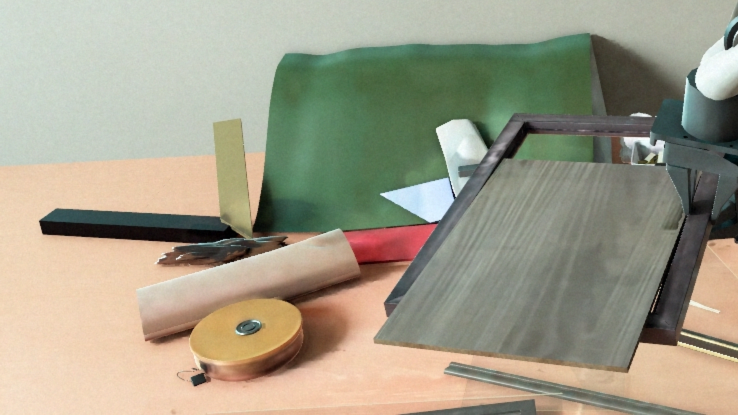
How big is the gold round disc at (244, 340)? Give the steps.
Actual size ≈ 15.7 cm
Edge pixels: (194, 355), (301, 324)
Size in pixels = √((301 - 194)² + (355 - 324)²) = 111 px
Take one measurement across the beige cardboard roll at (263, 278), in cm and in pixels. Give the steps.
Actual size ≈ 34.4 cm
Edge pixels: (140, 316), (352, 252)
Size in pixels = √((352 - 140)² + (316 - 252)²) = 221 px
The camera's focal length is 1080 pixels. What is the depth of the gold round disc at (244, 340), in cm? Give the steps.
Depth = focal length · actual size / size in pixels = 1080 · 15.7 / 111 = 152.8 cm
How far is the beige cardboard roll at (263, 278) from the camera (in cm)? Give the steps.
Depth = focal length · actual size / size in pixels = 1080 · 34.4 / 221 = 168.1 cm
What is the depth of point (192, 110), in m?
2.33
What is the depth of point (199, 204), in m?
2.13
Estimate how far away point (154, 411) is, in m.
1.51
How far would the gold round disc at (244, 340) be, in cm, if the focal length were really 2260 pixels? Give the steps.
Depth = focal length · actual size / size in pixels = 2260 · 15.7 / 111 = 319.7 cm
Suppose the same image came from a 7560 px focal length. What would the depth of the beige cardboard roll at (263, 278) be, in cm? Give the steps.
Depth = focal length · actual size / size in pixels = 7560 · 34.4 / 221 = 1176.8 cm
